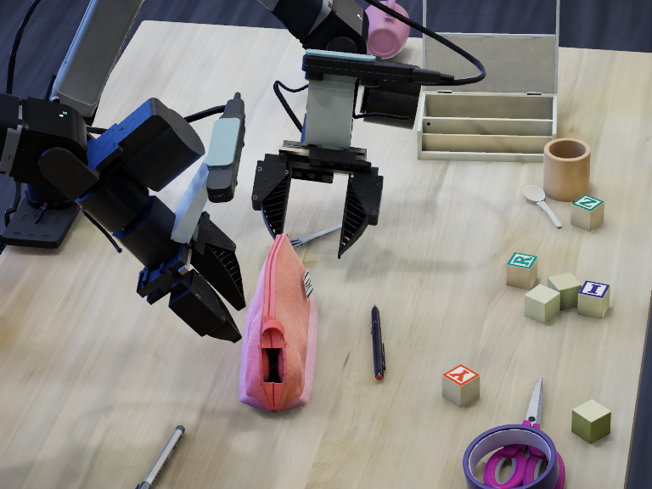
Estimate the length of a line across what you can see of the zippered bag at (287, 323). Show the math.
Physical size ≈ 8.1 cm
Edge pixels: (246, 319), (317, 327)
Size in pixels = sqrt((317 - 246)^2 + (327 - 319)^2) = 71 px
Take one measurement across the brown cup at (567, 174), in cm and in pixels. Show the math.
Physical size ≈ 7.8 cm
Edge pixels: (567, 138), (567, 201)
Size in pixels = 201 - 138 = 63 px
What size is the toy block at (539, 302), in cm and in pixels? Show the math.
Physical size ≈ 4.4 cm
Edge pixels: (524, 296), (559, 311)
Size in pixels = sqrt((559 - 524)^2 + (311 - 296)^2) = 38 px
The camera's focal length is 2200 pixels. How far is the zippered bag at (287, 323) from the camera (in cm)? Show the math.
Depth = focal length * physical size / size in pixels = 2200 * 8.1 / 71 = 251.0 cm
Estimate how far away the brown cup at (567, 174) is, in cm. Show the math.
Depth = focal length * physical size / size in pixels = 2200 * 7.8 / 63 = 272.4 cm
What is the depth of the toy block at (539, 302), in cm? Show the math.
Depth = focal length * physical size / size in pixels = 2200 * 4.4 / 38 = 254.7 cm
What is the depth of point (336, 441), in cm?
226.1
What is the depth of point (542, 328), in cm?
242.3
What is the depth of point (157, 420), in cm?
230.1
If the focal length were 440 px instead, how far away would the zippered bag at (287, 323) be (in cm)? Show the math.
Depth = focal length * physical size / size in pixels = 440 * 8.1 / 71 = 50.2 cm
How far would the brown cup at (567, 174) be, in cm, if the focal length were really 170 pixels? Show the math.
Depth = focal length * physical size / size in pixels = 170 * 7.8 / 63 = 21.0 cm
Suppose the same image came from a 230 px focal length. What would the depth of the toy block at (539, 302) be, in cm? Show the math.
Depth = focal length * physical size / size in pixels = 230 * 4.4 / 38 = 26.6 cm
